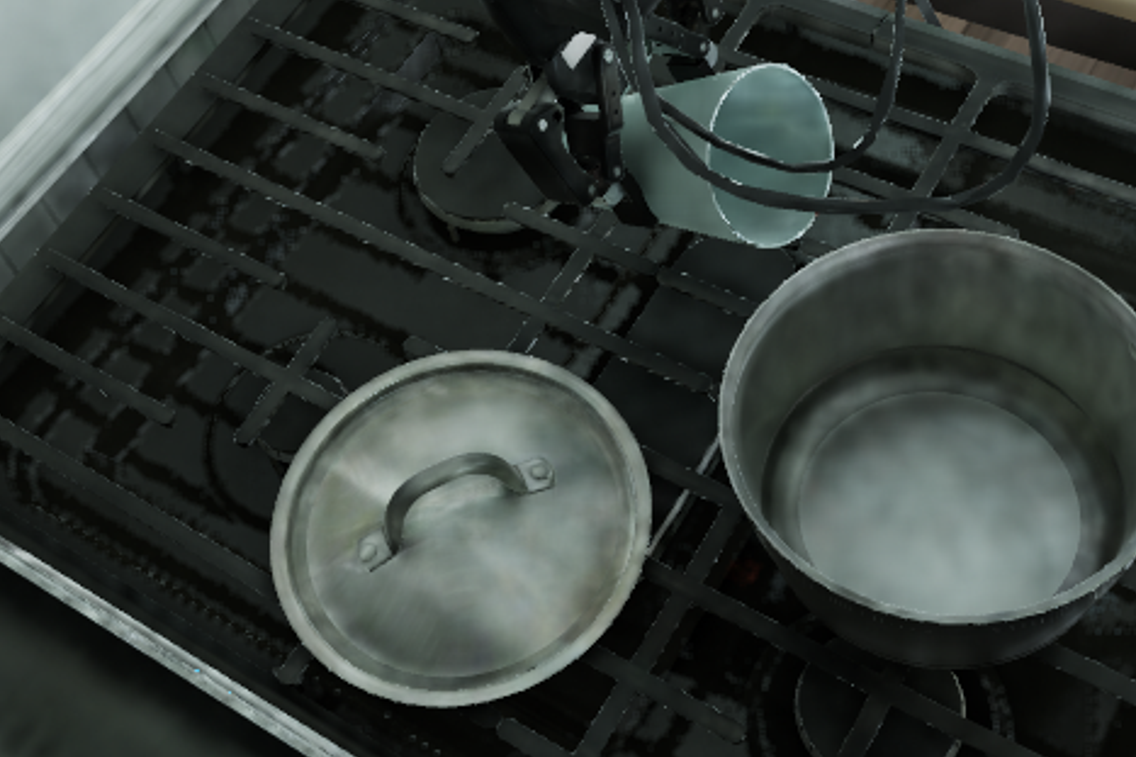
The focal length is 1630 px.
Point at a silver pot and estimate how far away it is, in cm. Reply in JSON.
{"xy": [913, 470], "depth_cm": 79.6}
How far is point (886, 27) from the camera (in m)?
0.97
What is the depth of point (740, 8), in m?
1.04
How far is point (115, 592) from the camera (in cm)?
84.6
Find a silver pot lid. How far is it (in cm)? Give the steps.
Pixel: (465, 582)
Edges: (272, 528), (651, 528)
Span in pixels = 651 - 272 = 379 px
Actual span ~ 19.5 cm
Depth = focal length * actual span / span in pixels = 1630 * 19.5 / 379 = 83.9 cm
